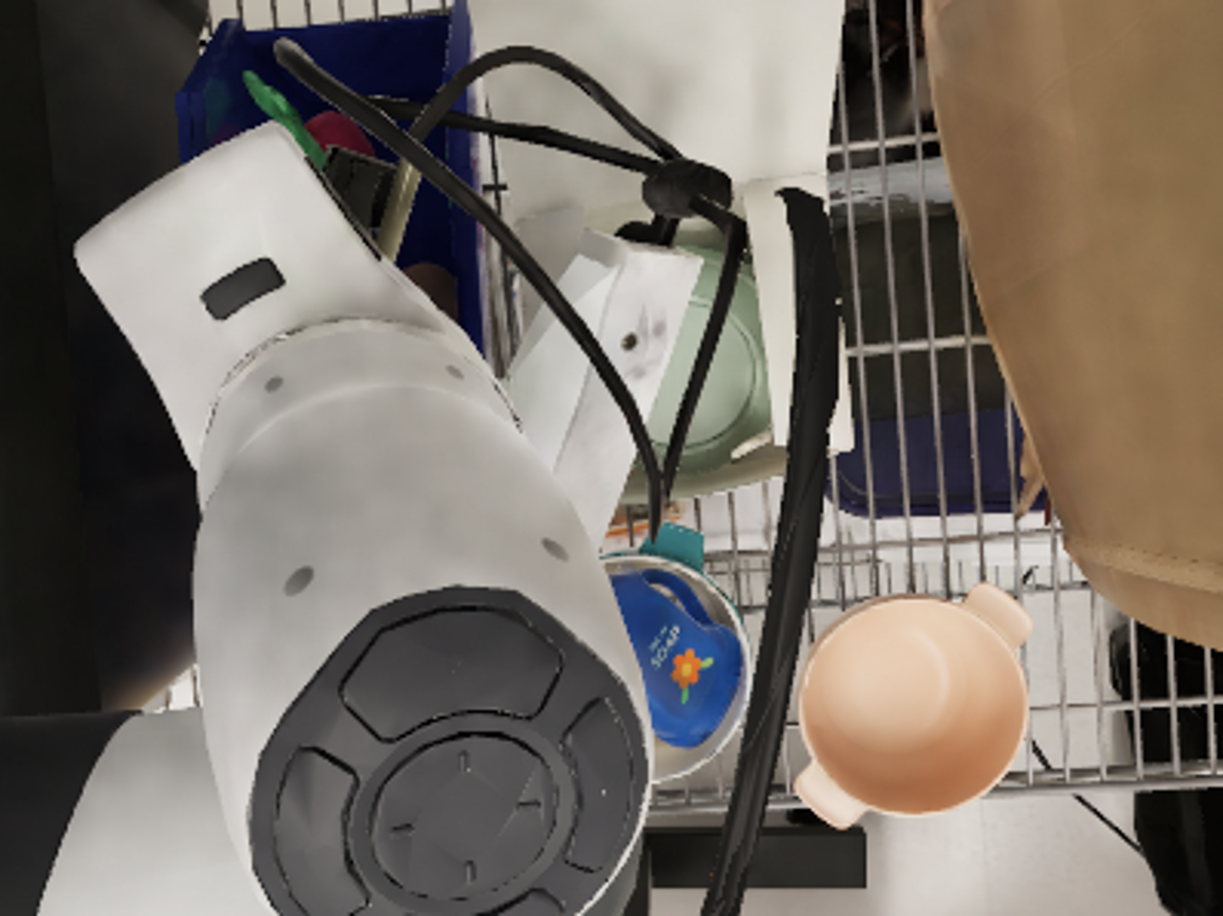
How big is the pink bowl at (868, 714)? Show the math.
Real size ≈ 12.2 cm
Edges: (796, 700), (1028, 707)
Apparent size = √((1028 − 796)² + (707 − 700)²) = 232 px
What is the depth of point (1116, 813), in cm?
130.9
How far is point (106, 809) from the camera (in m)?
0.223
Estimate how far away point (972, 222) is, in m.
0.554
